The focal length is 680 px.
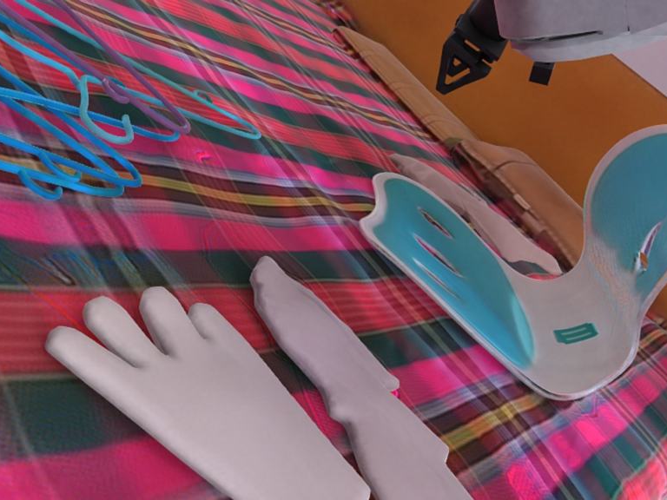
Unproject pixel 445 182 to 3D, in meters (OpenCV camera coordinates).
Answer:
(0.175, -0.106, 1.078)

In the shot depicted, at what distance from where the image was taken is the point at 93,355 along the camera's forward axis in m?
0.334

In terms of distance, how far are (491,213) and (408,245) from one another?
0.409 m

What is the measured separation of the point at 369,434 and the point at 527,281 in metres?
0.605

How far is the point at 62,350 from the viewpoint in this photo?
32.7cm

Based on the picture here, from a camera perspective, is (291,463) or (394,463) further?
(394,463)

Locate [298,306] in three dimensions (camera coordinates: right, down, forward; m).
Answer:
(-0.025, 0.040, 0.484)

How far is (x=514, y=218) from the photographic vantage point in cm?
130.3

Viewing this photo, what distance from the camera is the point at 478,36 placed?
84.3 cm

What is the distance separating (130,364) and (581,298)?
2.313 ft

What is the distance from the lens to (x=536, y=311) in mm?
913

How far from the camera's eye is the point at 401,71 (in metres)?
1.575

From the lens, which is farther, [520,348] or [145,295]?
[520,348]

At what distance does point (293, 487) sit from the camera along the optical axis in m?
0.349

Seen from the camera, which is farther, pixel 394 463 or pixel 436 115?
pixel 436 115

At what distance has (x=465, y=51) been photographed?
2.794 feet

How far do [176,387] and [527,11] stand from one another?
278 mm

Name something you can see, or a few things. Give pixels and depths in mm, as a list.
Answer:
- blue hanger (44, 176): 423 mm
- pale pinkish-grey cloth (496, 229): 1109 mm
- white glove (188, 404): 348 mm
- purple hanger (186, 128): 573 mm
